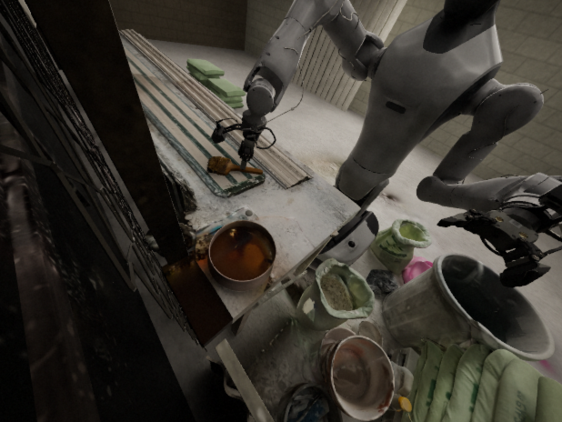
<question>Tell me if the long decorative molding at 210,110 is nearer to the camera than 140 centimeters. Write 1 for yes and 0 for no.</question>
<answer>1</answer>
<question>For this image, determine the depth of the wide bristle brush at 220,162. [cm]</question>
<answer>70.5 centimeters</answer>
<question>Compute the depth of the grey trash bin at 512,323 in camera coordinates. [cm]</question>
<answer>102.4 centimeters</answer>
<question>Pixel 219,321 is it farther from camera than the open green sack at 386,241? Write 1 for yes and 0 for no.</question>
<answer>0</answer>
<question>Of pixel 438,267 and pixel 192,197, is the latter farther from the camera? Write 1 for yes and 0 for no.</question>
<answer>0</answer>
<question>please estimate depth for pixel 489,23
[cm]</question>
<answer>47.6 centimeters</answer>
